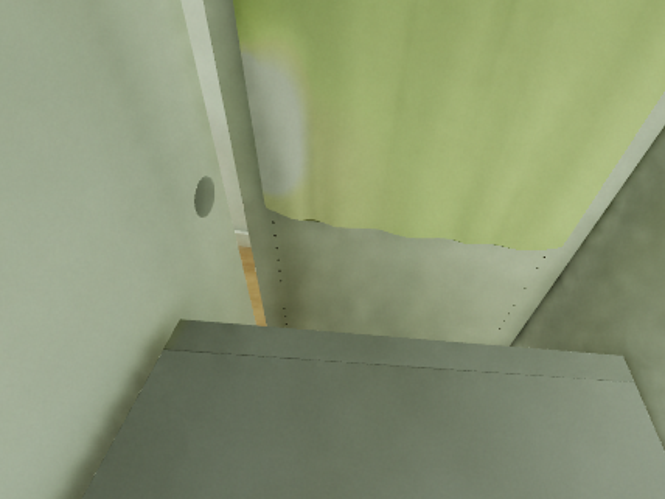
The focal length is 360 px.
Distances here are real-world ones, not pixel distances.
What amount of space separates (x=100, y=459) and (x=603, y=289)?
66.1 centimetres

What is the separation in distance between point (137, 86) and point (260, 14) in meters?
0.13

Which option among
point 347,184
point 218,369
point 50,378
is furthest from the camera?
point 347,184

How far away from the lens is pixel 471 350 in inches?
17.64

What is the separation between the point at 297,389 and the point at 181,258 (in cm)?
22.6

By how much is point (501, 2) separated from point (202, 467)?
520 millimetres

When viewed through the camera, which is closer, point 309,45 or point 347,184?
point 309,45

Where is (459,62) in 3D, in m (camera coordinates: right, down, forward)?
(0.139, -0.198, 0.344)

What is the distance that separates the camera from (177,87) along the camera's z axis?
453mm

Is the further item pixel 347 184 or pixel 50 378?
pixel 347 184

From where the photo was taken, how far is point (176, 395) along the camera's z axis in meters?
0.44

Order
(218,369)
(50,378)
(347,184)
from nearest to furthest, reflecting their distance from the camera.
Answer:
(50,378) → (218,369) → (347,184)

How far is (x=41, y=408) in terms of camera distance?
1.181 feet

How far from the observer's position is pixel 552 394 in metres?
0.40

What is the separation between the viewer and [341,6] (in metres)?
0.34

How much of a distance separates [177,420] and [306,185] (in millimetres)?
299

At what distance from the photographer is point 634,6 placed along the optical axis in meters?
0.27

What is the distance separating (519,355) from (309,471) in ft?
0.93

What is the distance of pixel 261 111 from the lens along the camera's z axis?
1.490 ft

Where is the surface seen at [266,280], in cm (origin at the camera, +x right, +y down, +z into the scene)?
(-10.2, 5.6, 78.4)

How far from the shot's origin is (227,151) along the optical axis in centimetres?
142.1

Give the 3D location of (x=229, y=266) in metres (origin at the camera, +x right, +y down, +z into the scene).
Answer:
(-0.149, 0.023, 0.690)
